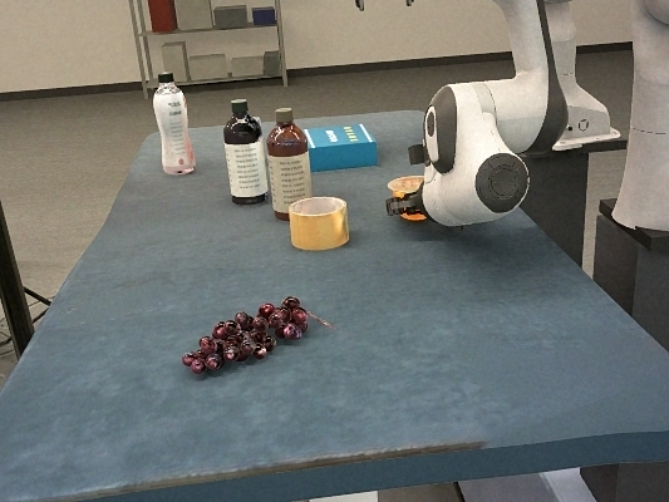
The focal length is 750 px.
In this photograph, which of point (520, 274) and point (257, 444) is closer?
point (257, 444)

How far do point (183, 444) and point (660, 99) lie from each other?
762 mm

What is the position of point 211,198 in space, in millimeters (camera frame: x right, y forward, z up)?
(-227, 1393, 96)

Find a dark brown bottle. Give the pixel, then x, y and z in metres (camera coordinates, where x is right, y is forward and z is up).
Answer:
[239,149], at (-0.164, 1.297, 0.174)

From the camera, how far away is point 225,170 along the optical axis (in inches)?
61.72

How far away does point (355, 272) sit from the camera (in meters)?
1.038

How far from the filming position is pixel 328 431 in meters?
0.707

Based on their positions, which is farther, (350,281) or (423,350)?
(350,281)

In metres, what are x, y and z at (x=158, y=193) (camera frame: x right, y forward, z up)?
(-0.335, 1.444, 0.109)

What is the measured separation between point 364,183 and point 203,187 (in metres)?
0.313

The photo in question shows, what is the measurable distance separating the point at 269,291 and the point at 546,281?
0.363 metres

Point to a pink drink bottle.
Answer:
(172,106)

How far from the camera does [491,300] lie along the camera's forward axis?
0.931 m

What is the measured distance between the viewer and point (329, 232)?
111.6cm

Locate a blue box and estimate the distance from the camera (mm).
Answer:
(329,144), 1497 mm

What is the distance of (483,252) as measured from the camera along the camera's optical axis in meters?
1.071

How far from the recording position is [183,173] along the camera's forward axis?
5.115 feet

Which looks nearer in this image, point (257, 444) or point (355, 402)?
point (257, 444)

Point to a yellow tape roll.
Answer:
(306, 224)

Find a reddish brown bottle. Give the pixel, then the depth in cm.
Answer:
(288, 154), 119.9 cm

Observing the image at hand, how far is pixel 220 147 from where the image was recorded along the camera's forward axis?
1749 millimetres

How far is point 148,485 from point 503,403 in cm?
33.8
